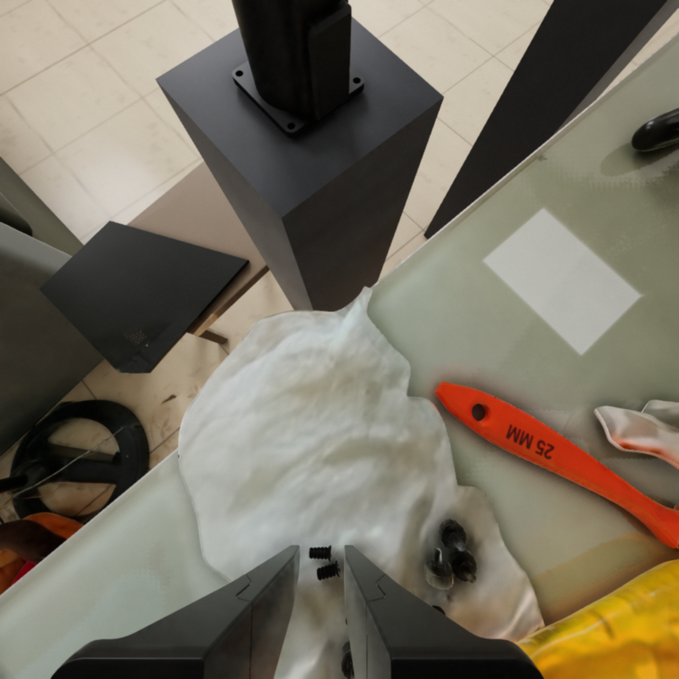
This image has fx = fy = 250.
> how far is it the black panel at (146, 294) to the black handled screwdriver at (657, 136)
Give it in mm. Leave out the unit.
695
> Find the distance between the black handled screwdriver at (657, 136) and the camera. Give it in mm. Leave out the unit.
147
> Looking at this photo, is the small crumpled white wipe at (656, 439) or the low stool at (201, 201) farther from where the picture was taken?
low stool
> Judging by depth only, is the orange handled brush at (526, 436) nearer to the viewer than the black panel at (146, 294)? (yes/no)
yes
> Calculate the distance from the orange handled brush at (526, 436) to the surface at (579, 276). Give it in mm. Leave out the unit.
99
